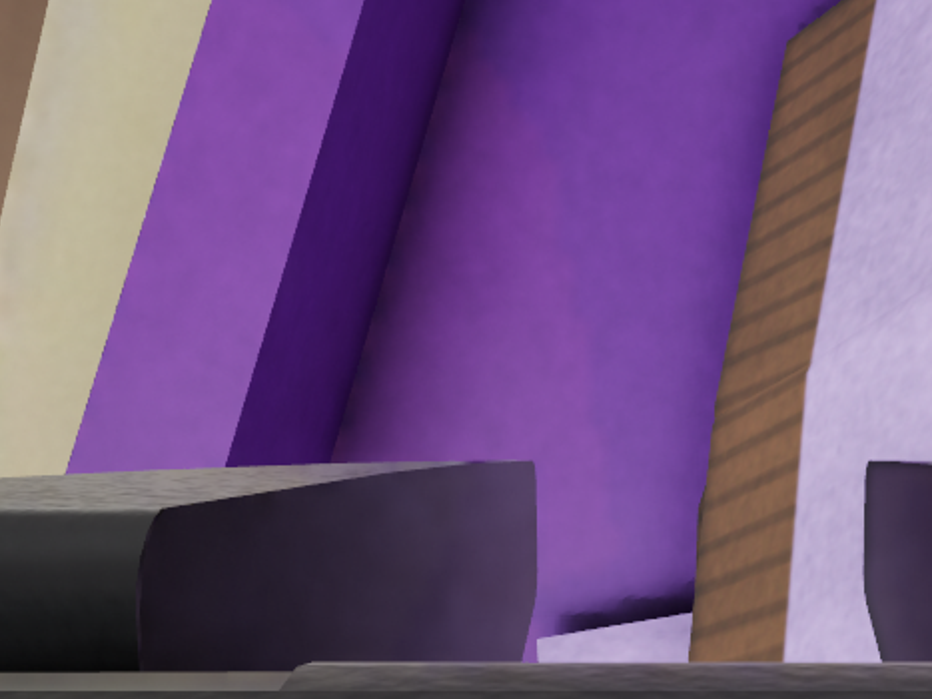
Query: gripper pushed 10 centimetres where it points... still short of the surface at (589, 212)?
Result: yes
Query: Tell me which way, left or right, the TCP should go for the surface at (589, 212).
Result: left
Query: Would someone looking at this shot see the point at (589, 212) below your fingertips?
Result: no
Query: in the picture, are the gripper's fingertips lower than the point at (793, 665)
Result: no
